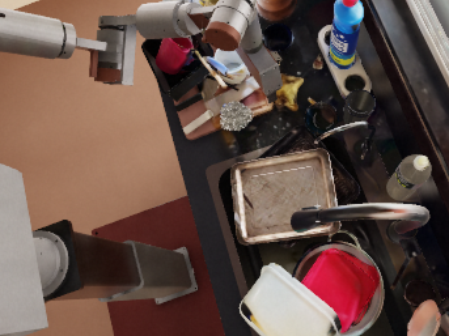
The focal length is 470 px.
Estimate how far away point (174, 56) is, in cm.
126.2
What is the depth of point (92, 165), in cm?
244.4
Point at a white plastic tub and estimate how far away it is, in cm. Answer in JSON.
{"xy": [291, 310], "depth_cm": 105.7}
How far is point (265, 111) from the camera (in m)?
1.280
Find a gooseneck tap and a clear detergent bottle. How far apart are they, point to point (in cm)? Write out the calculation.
Gooseneck tap: pixel (410, 211), depth ~ 77.4 cm
Clear detergent bottle: pixel (403, 190), depth ~ 105.3 cm
Offset across the image ~ 9.6 cm
Depth offset = 105.3 - 77.4 = 27.9 cm
Total distance = sqrt(offset across the image**2 + depth offset**2) = sqrt(9.6**2 + 27.9**2) = 29.5 cm
